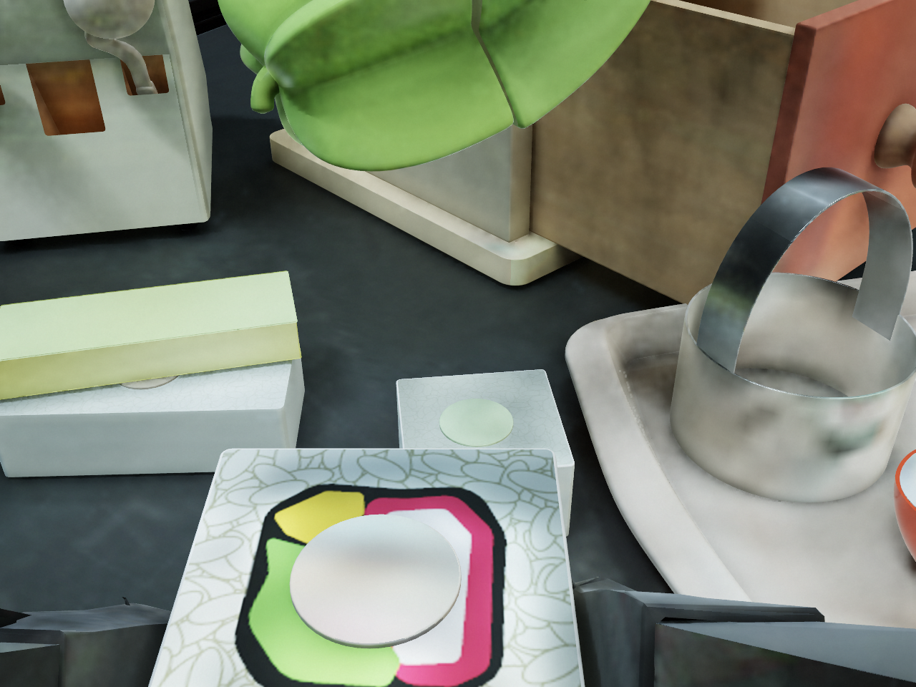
(1) Relative to the gripper, is the metal ring seen at [784, 442] on the left?
Solution: nope
(2) left or right of the gripper, the toy spoon?
Solution: left
(3) how far in front of the tool tip is the metal ring seen at [784, 442], along the approach
[millimeters]
Solution: 122
(4) Find the distance between the toy spoon and the camera. [millimeters]
Solution: 279
(5) Report the toy spoon's offset above or below the gripper's aim line in the gripper's own frame. [millimeters] Positive means down.
Solution: -92
